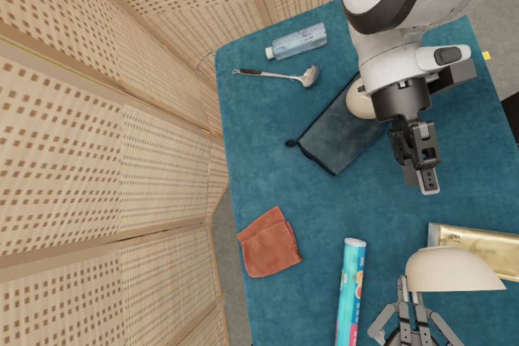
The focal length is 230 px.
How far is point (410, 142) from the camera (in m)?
0.344
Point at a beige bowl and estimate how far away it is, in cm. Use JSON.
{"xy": [440, 276], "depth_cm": 32.2}
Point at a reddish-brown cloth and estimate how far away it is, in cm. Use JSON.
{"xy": [264, 248], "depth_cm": 66.9}
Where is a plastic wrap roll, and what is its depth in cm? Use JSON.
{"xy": [346, 329], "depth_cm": 55.0}
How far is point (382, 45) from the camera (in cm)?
33.5
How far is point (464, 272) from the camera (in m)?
0.312
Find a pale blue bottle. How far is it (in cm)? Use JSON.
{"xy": [302, 39], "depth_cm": 67.3}
